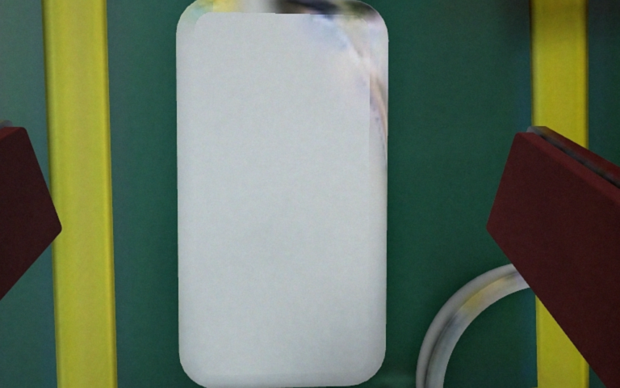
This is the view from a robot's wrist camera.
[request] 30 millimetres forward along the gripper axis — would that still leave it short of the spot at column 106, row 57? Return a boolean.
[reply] true
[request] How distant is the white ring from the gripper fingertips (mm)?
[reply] The white ring is located 95 millimetres from the end effector's fingertips.
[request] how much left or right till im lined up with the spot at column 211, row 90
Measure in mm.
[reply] With respect to the gripper tips, the lateral displacement of the spot at column 211, row 90 is 20 millimetres left.
